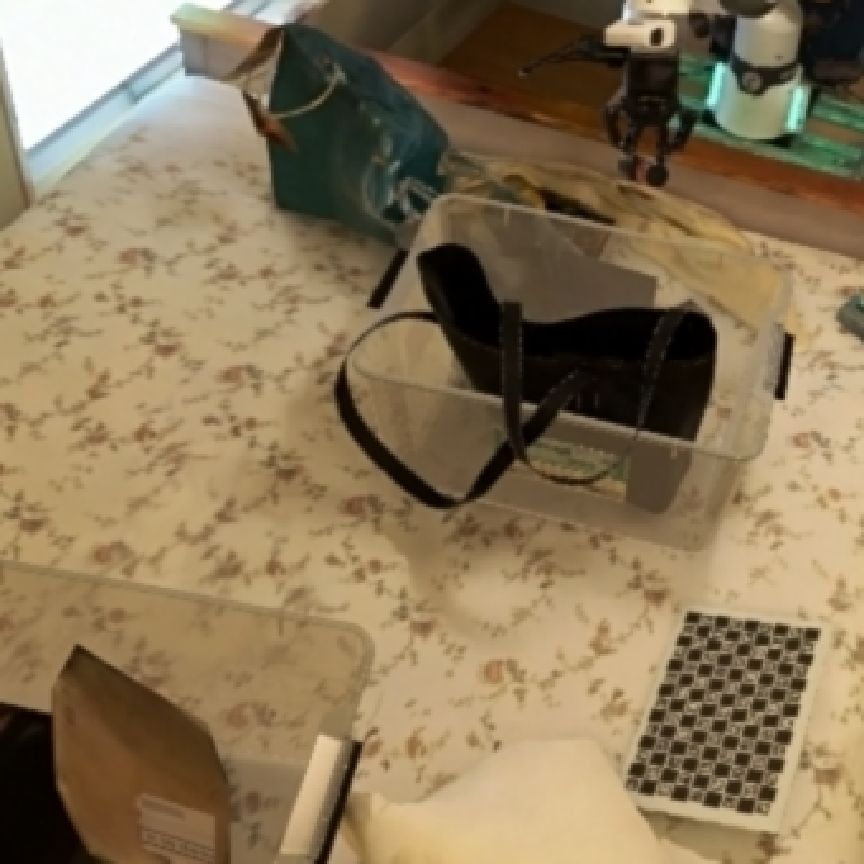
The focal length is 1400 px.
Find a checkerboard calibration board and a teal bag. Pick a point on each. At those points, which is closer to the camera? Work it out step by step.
Checkerboard calibration board: at (723, 733), depth ~ 168.2 cm
Teal bag: at (343, 105), depth ~ 218.8 cm
Compare the depths: 168.2 < 218.8
Closer to the camera: checkerboard calibration board
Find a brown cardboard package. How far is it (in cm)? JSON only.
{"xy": [140, 776], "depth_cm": 148.2}
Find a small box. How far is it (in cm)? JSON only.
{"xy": [857, 312], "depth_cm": 224.6}
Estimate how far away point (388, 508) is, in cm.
194.8
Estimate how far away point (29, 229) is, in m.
2.316
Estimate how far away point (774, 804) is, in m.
1.591
